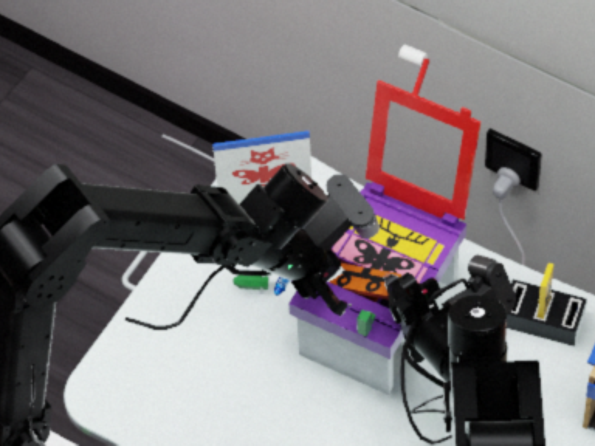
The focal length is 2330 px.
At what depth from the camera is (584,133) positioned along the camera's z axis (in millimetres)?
3186

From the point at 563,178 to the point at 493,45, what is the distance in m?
0.25

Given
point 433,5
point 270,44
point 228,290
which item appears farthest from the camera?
point 270,44

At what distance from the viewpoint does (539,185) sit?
10.962 ft

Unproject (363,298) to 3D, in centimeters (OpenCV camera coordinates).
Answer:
(7.6, 8.6, 267.8)

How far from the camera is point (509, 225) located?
3417 mm

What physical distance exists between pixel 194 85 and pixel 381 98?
1.07 metres

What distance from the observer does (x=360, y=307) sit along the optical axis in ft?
8.76

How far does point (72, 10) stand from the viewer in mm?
3746

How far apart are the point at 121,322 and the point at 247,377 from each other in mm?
172

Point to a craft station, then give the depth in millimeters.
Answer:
[412, 200], 2738 millimeters

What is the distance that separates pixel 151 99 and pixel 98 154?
12.3 centimetres

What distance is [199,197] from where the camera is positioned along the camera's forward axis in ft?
8.07

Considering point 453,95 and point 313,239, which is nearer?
point 313,239

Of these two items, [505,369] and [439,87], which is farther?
[439,87]

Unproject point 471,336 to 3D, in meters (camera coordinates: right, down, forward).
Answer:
(0.184, 0.120, 2.454)

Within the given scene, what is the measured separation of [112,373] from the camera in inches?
109.05

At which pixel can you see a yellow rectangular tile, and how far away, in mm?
(397, 242), 2721 mm

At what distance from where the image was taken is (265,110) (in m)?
3.63
